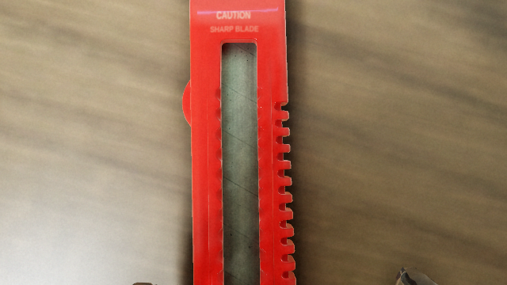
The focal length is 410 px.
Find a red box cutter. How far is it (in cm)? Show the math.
Pixel: (230, 223)
Edge pixels: (190, 144), (282, 140)
Size in pixels = sqrt((282 - 190)^2 + (144 - 140)^2) = 92 px
Real size ≈ 2.2 cm
Depth = focal length * real size / size in pixels = 410 * 2.2 / 92 = 9.8 cm
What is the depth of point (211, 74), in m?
0.097
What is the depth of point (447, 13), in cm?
10.9
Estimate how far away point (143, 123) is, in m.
0.108
